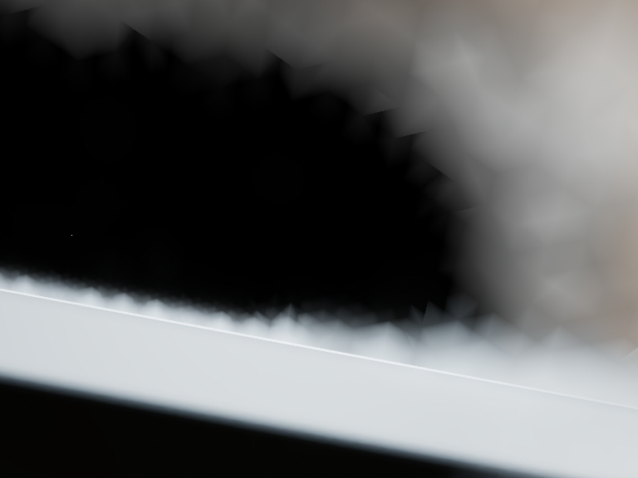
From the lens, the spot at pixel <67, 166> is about 1.44 metres away.
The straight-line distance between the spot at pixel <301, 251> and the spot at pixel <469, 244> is 0.55 metres.
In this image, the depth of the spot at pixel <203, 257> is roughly 1.48 metres.
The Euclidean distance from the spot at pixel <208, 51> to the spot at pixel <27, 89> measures 0.59 metres.
